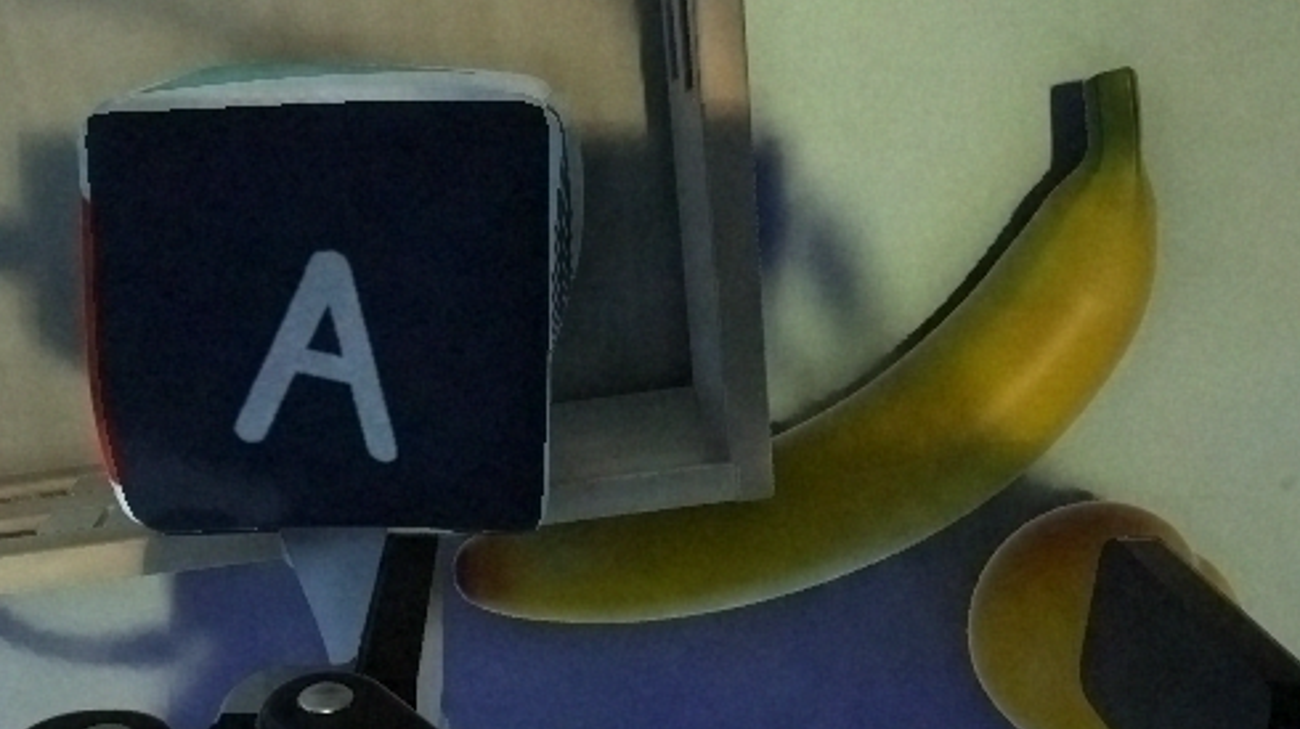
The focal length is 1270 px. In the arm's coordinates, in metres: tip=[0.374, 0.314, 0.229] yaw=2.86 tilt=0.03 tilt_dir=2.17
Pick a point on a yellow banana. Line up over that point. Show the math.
Yellow banana: pixel (921, 462)
Going straight down, the gripper lands at: (643, 308)
Offset right in the picture ≈ 0.058 m
Offset up in the picture ≈ -0.026 m
Picture right, in the arm's axes = (cos(yaw), sin(yaw)) = (cos(2.86), sin(2.86)) = (-0.961, 0.278)
Picture up, in the arm's axes = (-sin(yaw), cos(yaw)) = (-0.278, -0.961)
Move = offset right × picture right + offset up × picture up = 0.058 × (-0.961, 0.278) + (-0.026) × (-0.278, -0.961) = (-0.049, 0.041) m
Target = tip + move = (0.374, 0.314) + (-0.049, 0.041) = (0.325, 0.355) m
Distance to move = √((-0.049)² + 0.041²) = 0.064 m
Already lined up (within 0.02 m)? 0.064 ≥ 0.02, so no
